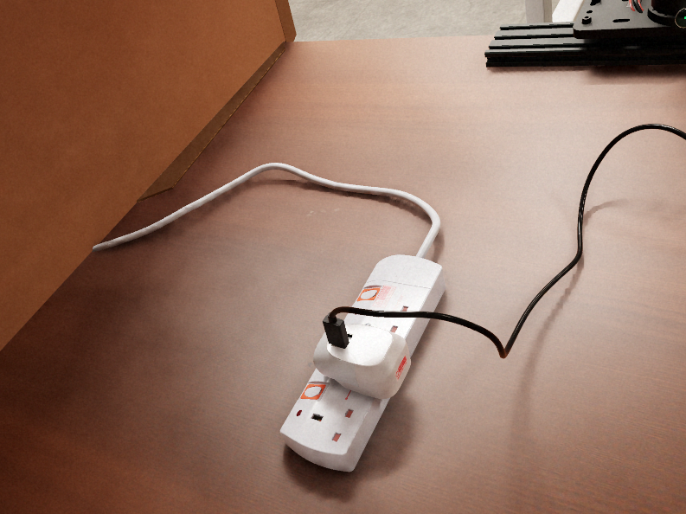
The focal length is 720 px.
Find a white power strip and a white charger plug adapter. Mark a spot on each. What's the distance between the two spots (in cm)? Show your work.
White power strip: at (320, 438), depth ≈ 54.2 cm
White charger plug adapter: at (383, 360), depth ≈ 53.0 cm
Gap across the image ≈ 7.5 cm
Depth gap = 54.2 - 53.0 = 1.2 cm
Total distance = sqrt(gap across the image^2 + depth gap^2) = sqrt(7.5^2 + 1.2^2) = 7.6 cm
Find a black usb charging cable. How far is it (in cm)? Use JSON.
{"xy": [480, 329], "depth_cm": 46.0}
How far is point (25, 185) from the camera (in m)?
0.752
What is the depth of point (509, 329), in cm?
58.2
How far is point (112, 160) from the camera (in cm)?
83.9
